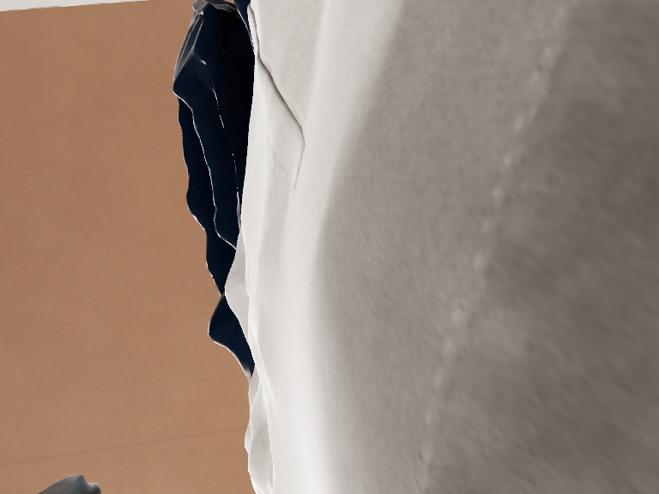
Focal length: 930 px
How far laterally do the gripper fingers have to travel to be aligned with point (x=323, y=53)? Tell me briefly.
Estimate: 0.021 m to the left.

How far laterally do the gripper fingers have to travel to be aligned with point (x=349, y=125)? Tell me briefly.
Estimate: 0.014 m to the left.

How far laterally do the gripper fingers have to travel to be aligned with point (x=290, y=124)? Tell me briefly.
Estimate: 0.028 m to the left.

Which way in the onboard image, up or down, gets the tool pointing at point (x=349, y=125)? Tell me briefly.
Up in the wrist-cam view.

Is the gripper going to be short of point (x=349, y=125) even after moving 0.02 m in the direction it points?
Yes.

Would point (x=323, y=53) remain out ahead of the end effector after it moves 0.1 m forward?
No.

